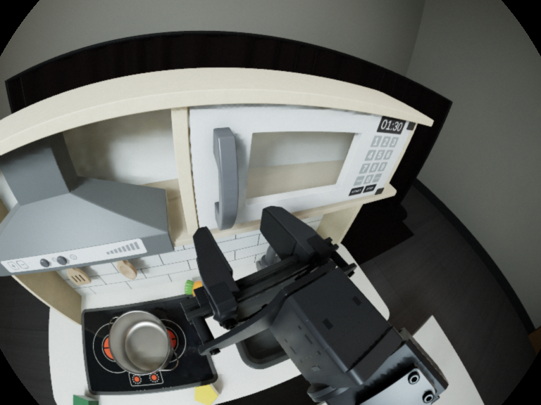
- Depth reading at the wooden slotted spatula at column 82, row 279?
- 25.9cm
- Which sits in front relative to the camera, the surface at column 372, row 256 or the wooden spoon at column 126, row 267?
- the wooden spoon at column 126, row 267
- The pot at column 144, row 353 — depth?
- 27.5cm
- Tell me how far it is between the wooden slotted spatula at column 82, row 279 and the pot at column 144, row 353.
- 17.8cm
- nearer the camera? the surface at column 34, row 205 or the yellow block at column 203, row 391
- the surface at column 34, row 205
